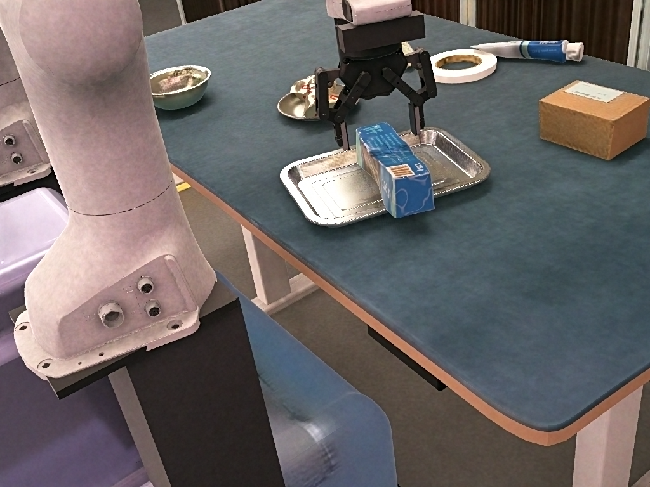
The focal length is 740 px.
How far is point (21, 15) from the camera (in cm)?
55.0
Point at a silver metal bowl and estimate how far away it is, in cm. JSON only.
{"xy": [178, 93], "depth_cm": 125.1}
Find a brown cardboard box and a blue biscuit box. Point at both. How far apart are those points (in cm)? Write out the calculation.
Brown cardboard box: at (595, 120), depth: about 94.9 cm
Blue biscuit box: at (405, 190), depth: about 85.0 cm
Gap in the image plane: about 27.1 cm
Depth gap = 94.9 - 85.0 = 9.9 cm
Straight-line distance = sqrt(gap in the image plane^2 + depth gap^2) = sqrt(27.1^2 + 9.9^2) = 28.9 cm
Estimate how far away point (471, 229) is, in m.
0.872
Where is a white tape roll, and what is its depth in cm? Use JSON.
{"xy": [477, 71], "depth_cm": 122.7}
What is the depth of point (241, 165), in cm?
108.6
